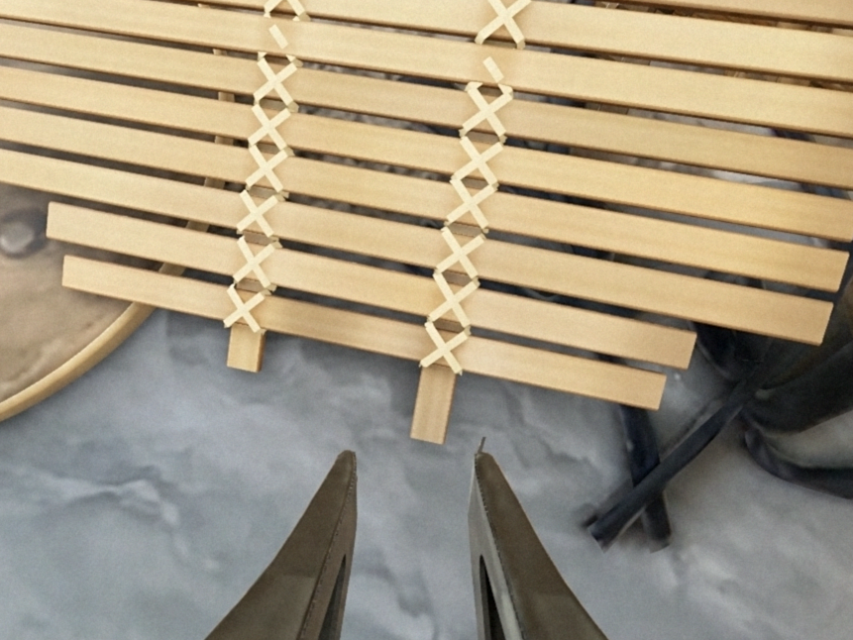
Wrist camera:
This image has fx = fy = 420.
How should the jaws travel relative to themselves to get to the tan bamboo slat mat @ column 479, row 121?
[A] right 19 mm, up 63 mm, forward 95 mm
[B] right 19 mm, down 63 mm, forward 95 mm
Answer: A
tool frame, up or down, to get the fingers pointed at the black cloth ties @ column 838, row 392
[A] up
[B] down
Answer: B
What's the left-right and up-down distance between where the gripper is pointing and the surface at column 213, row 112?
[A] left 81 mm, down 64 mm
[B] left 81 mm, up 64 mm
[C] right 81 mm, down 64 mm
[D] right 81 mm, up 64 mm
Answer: B
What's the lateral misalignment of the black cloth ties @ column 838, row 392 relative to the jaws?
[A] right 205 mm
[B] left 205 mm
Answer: A
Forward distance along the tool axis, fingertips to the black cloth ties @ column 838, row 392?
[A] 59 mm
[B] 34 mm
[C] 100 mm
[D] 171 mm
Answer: C
